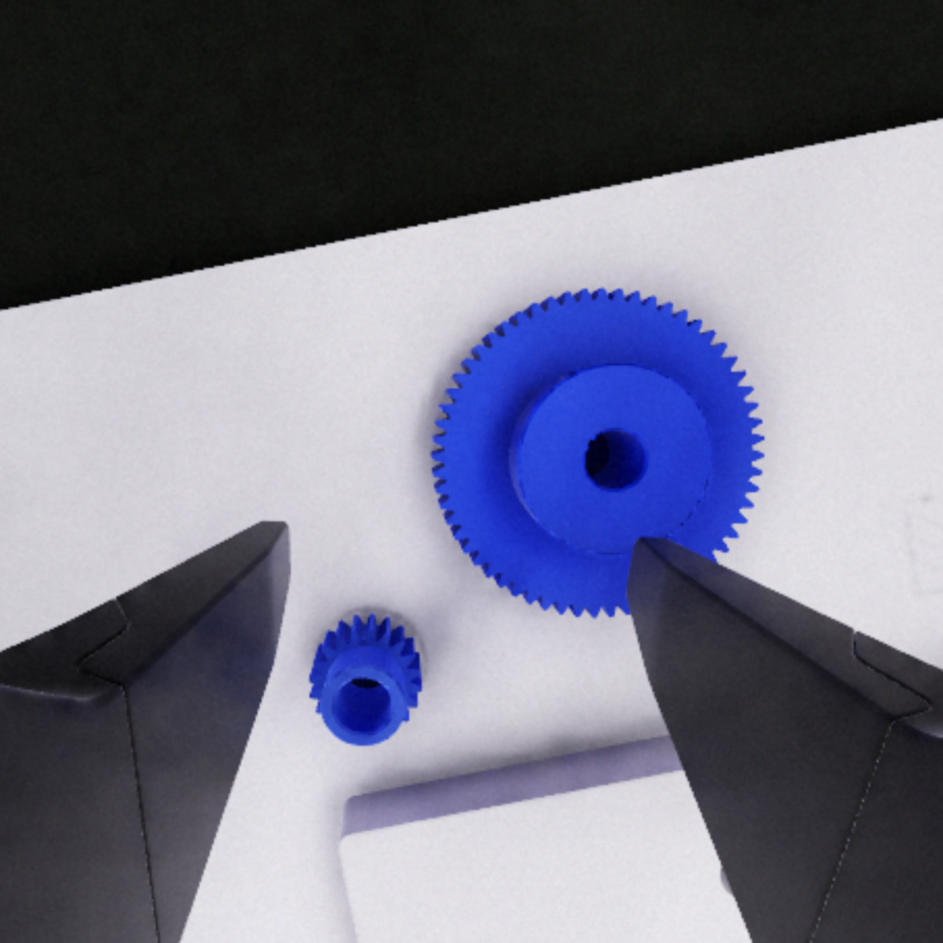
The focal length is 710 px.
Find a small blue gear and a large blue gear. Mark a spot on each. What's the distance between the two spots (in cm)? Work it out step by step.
Small blue gear: pixel (385, 651), depth ~ 13.6 cm
Large blue gear: pixel (520, 482), depth ~ 12.4 cm
Gap across the image ~ 4.0 cm
Depth gap = 13.6 - 12.4 = 1.2 cm
Distance = sqrt(gap across the image**2 + depth gap**2) = sqrt(4.0**2 + 1.2**2) = 4.2 cm
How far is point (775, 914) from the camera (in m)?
0.072
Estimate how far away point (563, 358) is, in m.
0.132
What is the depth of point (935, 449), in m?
0.143
